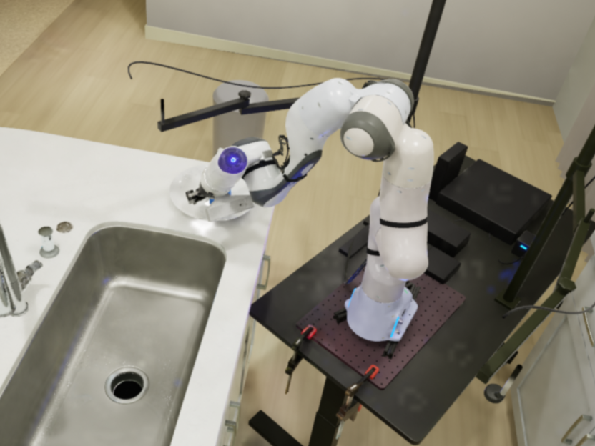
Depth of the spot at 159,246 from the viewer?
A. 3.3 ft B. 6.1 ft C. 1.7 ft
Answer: B
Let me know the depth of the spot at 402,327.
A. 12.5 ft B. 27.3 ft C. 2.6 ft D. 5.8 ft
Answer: D
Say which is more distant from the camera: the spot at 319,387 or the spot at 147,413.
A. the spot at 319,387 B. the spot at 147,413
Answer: A
